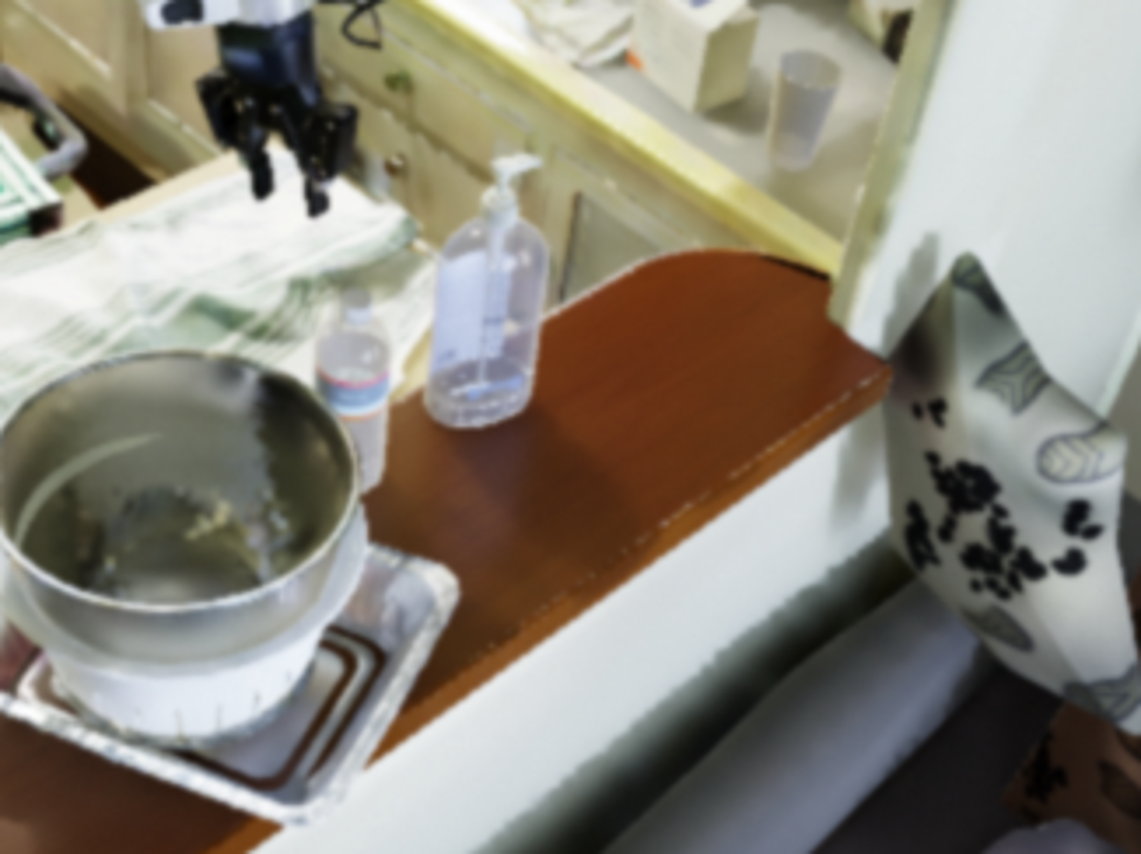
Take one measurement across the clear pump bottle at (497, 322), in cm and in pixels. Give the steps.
Actual size ≈ 9.4 cm
Edges: (430, 317), (538, 326)
Apparent size = √((538 - 430)² + (326 - 317)²) = 108 px
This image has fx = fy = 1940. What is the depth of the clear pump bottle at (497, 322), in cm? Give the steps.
Distance from the camera = focal length × actual size / apparent size = 1940 × 9.4 / 108 = 168.9 cm
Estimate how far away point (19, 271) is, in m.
2.002
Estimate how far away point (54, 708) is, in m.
1.460
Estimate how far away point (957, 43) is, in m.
1.691
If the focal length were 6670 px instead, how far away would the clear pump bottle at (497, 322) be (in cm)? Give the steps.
Distance from the camera = focal length × actual size / apparent size = 6670 × 9.4 / 108 = 580.5 cm
